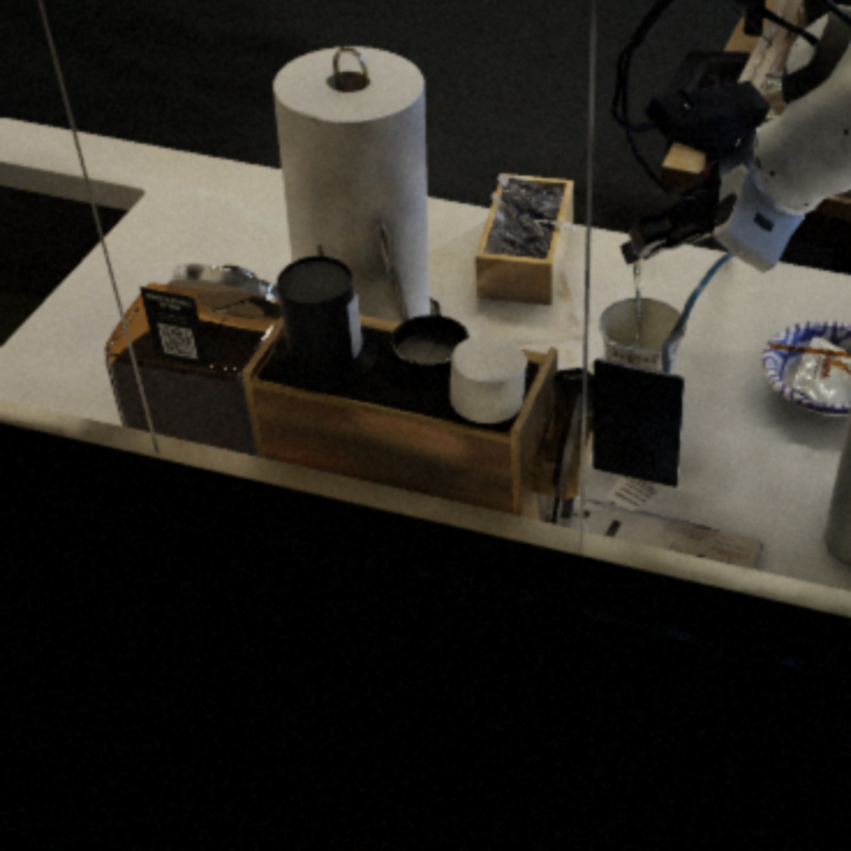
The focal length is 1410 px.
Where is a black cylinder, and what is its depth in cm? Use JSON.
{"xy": [343, 345], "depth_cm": 121.9}
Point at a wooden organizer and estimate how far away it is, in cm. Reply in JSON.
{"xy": [419, 422], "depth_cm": 120.8}
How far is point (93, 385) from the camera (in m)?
1.510
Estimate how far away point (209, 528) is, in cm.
123.3
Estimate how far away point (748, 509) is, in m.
1.399
